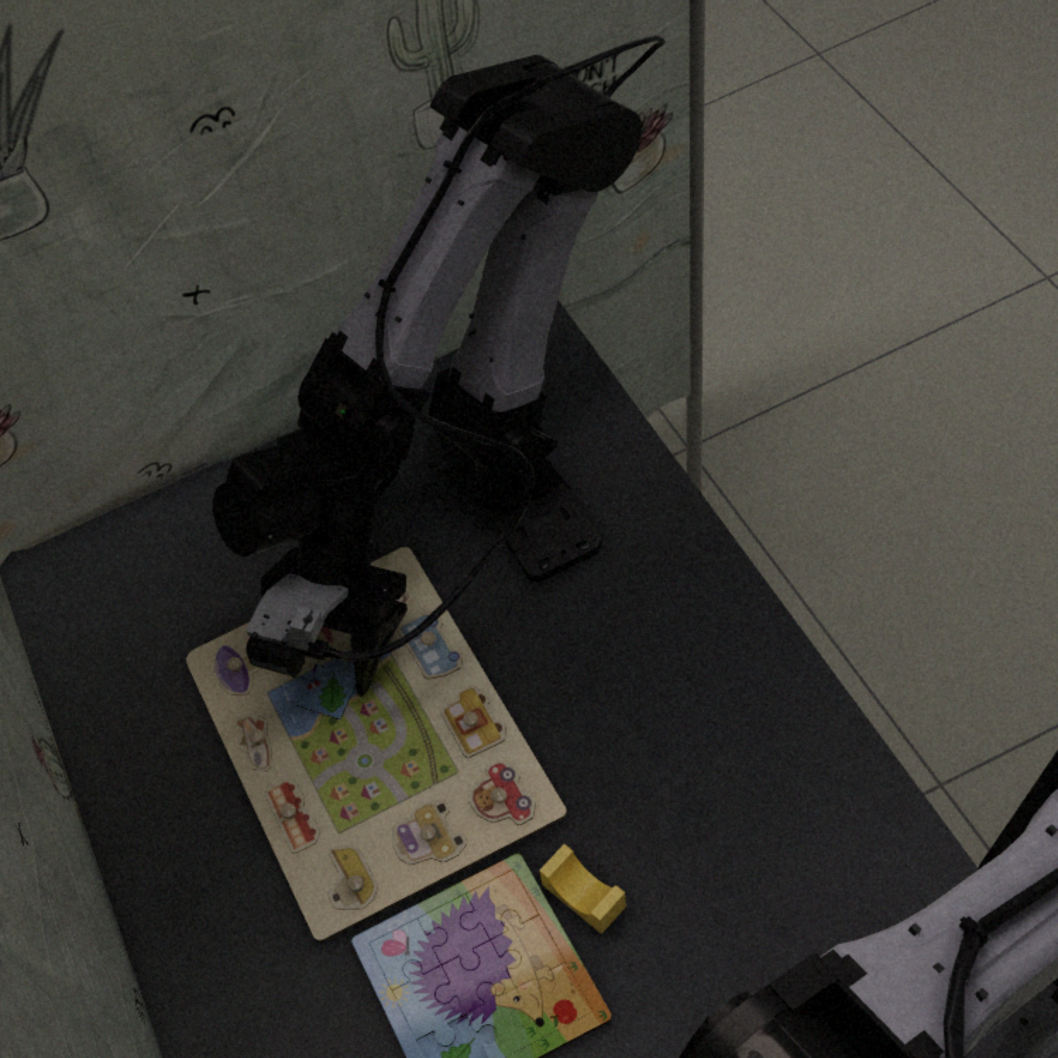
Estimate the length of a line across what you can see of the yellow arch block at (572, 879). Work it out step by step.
Actual span ≈ 6.4 cm
Endpoints: (548, 860), (617, 916)
Span in the image = √((617 - 548)² + (916 - 860)²) = 89 px
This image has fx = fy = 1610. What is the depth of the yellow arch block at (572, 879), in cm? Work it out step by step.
Depth = focal length × actual span / span in the image = 1610 × 6.4 / 89 = 115.8 cm
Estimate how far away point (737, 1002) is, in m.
0.617
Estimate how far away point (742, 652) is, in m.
1.289
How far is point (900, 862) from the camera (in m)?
1.173
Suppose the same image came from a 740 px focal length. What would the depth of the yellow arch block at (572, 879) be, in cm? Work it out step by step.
Depth = focal length × actual span / span in the image = 740 × 6.4 / 89 = 53.2 cm
